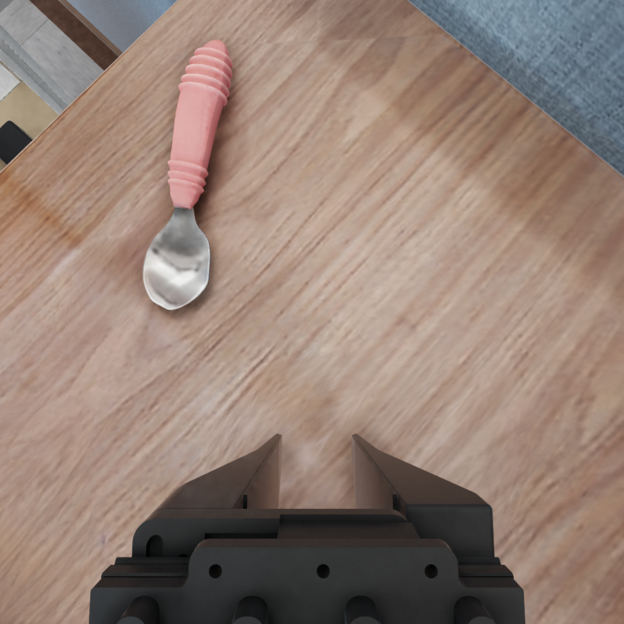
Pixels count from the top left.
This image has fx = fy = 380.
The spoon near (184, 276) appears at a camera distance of 185mm.
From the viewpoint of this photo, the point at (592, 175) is 194mm away.
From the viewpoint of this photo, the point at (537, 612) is 174mm away.
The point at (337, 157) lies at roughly 194mm from the camera.
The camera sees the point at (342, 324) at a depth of 186mm.
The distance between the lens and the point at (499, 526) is 177mm.
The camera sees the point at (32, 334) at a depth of 184mm.
